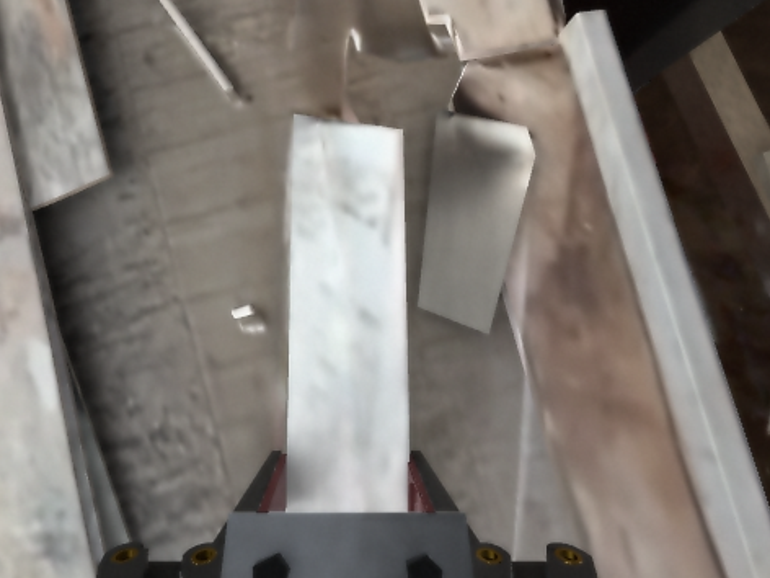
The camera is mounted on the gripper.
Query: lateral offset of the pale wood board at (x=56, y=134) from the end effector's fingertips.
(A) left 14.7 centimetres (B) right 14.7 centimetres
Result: A
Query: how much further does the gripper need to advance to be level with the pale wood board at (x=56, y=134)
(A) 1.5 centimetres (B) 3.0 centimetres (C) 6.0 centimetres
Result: A
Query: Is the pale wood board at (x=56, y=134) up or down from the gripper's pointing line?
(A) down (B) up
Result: B
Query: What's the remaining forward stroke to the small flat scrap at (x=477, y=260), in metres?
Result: 0.017 metres.
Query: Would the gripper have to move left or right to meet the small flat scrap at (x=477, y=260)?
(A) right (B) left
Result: A
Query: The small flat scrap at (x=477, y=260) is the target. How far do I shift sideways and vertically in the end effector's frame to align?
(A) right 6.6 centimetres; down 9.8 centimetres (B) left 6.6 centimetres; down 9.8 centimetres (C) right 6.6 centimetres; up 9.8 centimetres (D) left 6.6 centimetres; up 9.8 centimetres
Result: C
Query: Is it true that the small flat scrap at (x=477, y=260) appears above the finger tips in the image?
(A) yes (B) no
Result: A
